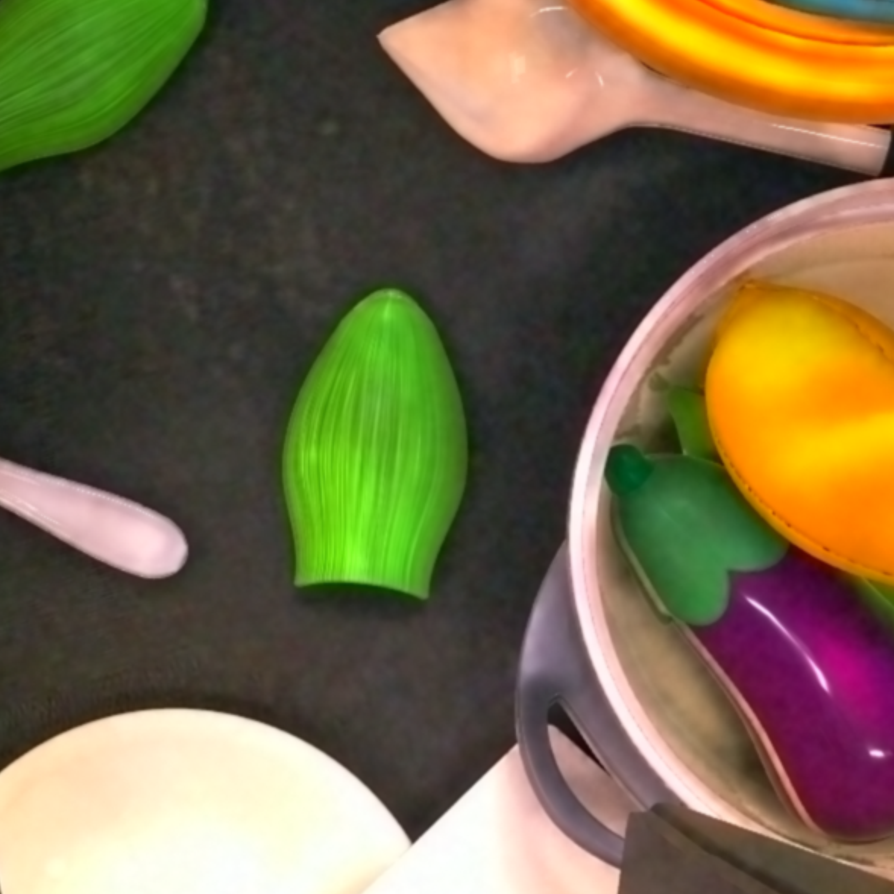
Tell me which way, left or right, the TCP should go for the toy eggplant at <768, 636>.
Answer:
Right
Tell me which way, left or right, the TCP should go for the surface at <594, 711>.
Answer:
Right
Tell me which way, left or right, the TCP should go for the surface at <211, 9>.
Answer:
Left
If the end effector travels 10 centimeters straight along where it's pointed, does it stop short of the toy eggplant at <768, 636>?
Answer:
Yes
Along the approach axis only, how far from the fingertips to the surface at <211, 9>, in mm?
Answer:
271 millimeters
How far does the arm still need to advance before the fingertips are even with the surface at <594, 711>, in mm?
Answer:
139 millimeters
